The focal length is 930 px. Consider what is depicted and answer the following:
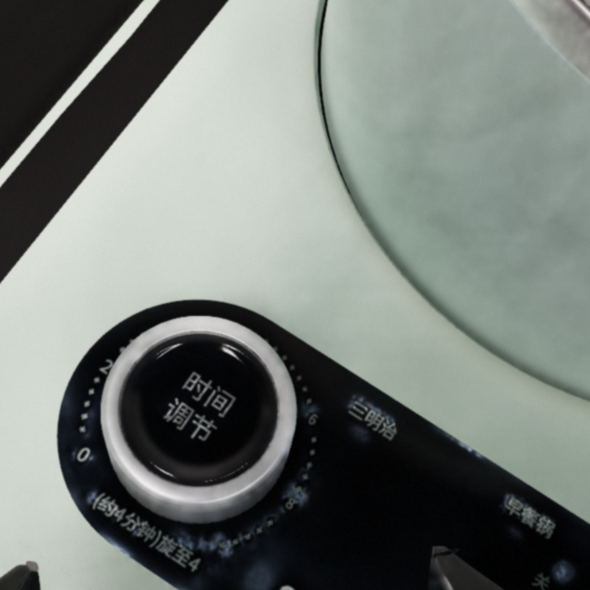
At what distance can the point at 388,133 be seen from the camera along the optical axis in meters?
0.163

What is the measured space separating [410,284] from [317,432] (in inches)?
1.41

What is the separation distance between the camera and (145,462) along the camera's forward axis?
5.84 inches

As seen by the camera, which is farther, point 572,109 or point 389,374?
point 389,374

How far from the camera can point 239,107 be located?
0.643 feet

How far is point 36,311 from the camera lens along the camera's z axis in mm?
177

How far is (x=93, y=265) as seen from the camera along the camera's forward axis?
0.181 meters

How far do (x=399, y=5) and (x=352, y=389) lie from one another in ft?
0.235

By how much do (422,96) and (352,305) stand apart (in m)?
0.051

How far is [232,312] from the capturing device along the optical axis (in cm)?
18.0

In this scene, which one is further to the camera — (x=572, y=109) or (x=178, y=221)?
(x=178, y=221)

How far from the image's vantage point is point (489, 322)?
175mm

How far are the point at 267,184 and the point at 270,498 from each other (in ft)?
0.209

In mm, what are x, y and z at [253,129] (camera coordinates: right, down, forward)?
(-9, -34, 195)

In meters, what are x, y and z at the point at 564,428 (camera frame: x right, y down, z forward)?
(0.052, 0.026, 0.179)

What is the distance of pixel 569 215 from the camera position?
0.132 metres

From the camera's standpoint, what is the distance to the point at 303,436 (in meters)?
0.173

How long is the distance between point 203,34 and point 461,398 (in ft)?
0.309

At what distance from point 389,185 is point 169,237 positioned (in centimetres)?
4.5

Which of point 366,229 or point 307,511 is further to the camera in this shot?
point 366,229

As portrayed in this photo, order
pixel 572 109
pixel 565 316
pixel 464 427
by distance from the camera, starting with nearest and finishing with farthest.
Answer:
pixel 572 109, pixel 565 316, pixel 464 427

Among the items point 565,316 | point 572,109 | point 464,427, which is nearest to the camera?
point 572,109

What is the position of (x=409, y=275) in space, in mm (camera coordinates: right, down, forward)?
(23, -4, 187)
